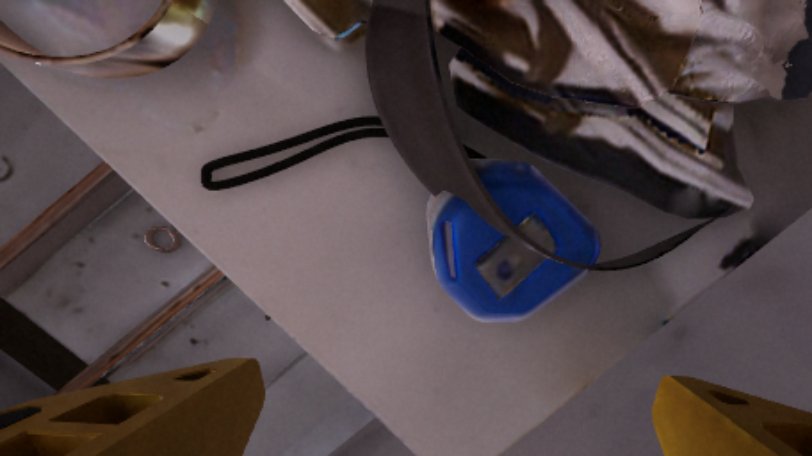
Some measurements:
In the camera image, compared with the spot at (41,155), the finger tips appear lower.
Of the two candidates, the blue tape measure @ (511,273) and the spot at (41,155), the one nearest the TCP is the blue tape measure @ (511,273).
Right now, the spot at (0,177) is 0.440 m from the gripper tips.
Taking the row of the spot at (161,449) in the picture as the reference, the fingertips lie above it.
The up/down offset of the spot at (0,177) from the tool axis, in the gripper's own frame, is 0.017 m down.
